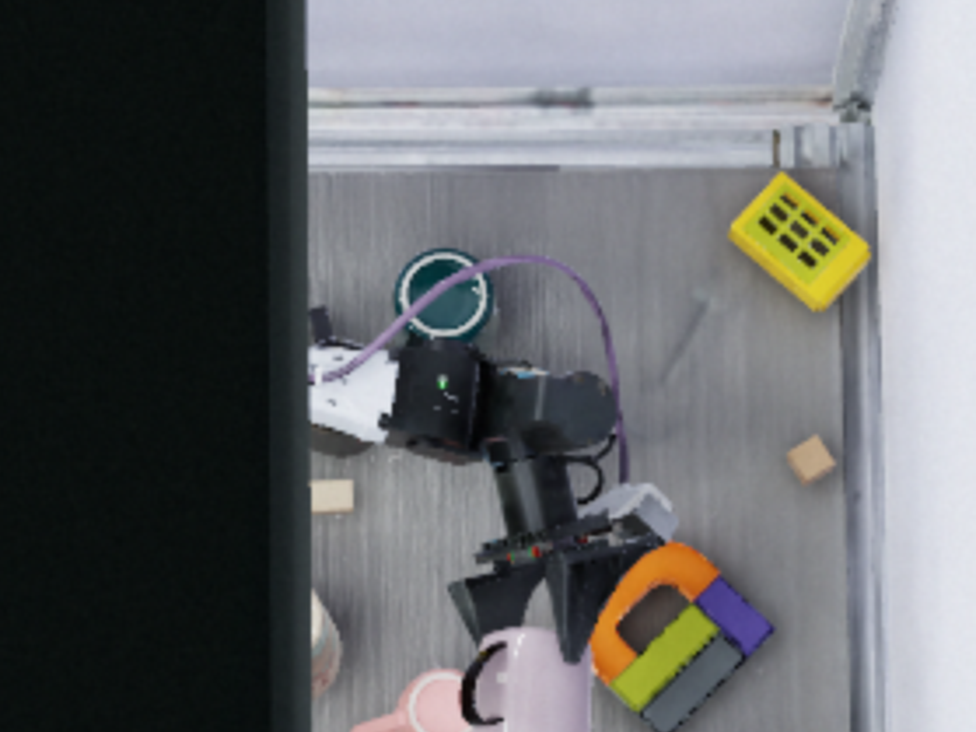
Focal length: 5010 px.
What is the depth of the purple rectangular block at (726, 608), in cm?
405.9
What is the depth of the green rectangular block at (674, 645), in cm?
406.0
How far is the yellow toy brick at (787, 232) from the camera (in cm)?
408.8
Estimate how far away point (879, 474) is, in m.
4.137
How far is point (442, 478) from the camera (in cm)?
411.9
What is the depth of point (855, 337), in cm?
415.2
